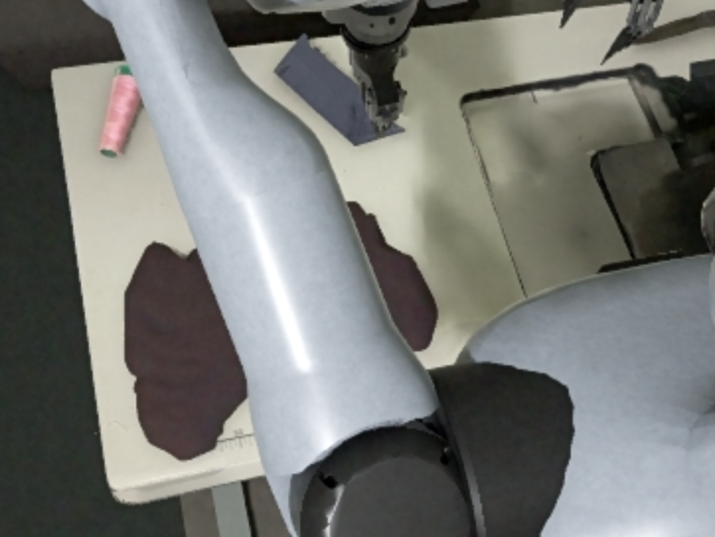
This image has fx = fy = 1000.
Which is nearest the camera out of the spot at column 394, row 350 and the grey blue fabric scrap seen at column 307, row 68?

The spot at column 394, row 350.

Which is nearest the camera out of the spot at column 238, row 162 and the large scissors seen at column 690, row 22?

The spot at column 238, row 162.

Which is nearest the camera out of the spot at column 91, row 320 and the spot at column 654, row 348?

The spot at column 654, row 348.

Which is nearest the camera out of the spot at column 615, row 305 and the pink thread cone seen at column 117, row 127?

The spot at column 615, row 305.

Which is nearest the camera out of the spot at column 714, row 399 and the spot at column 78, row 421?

The spot at column 714, row 399.

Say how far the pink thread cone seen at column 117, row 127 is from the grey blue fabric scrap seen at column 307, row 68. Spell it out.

Two hundred thirty-eight millimetres.

